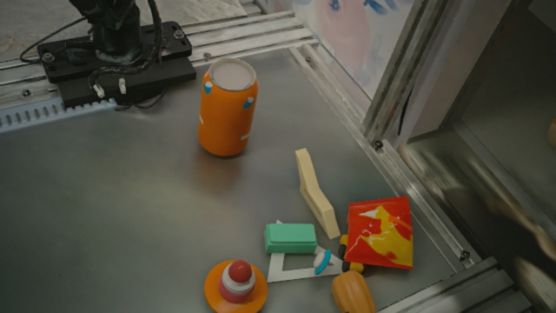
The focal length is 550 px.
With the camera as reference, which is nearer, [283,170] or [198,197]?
[198,197]

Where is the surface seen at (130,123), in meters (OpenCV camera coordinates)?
(-0.190, -0.042, 0.714)

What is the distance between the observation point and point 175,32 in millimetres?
807

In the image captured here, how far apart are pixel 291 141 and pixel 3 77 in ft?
1.282

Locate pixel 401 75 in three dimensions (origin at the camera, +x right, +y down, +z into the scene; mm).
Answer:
(151, -99, 674)

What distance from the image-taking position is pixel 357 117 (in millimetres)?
799

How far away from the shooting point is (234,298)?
55.4 centimetres

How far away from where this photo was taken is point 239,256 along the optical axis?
0.618 m

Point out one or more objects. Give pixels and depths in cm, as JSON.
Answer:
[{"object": "white set square", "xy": [274, 275], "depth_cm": 60.6}, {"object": "orange can", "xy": [225, 105], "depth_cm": 62.8}, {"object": "cream angled bar", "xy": [314, 201], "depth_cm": 66.2}, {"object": "round tiered toy", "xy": [242, 295], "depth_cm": 55.2}, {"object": "mint toy brick", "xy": [287, 233], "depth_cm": 61.6}]

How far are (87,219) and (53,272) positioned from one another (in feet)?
0.229

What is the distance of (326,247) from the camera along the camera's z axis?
64.5 centimetres

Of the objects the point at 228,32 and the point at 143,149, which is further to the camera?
the point at 228,32

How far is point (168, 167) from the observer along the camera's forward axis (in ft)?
2.230

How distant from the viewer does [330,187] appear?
0.703 m

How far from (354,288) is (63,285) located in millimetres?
297

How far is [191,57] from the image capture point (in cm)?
82.1

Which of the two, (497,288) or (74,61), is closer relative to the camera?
(497,288)

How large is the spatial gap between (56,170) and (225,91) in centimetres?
22.1
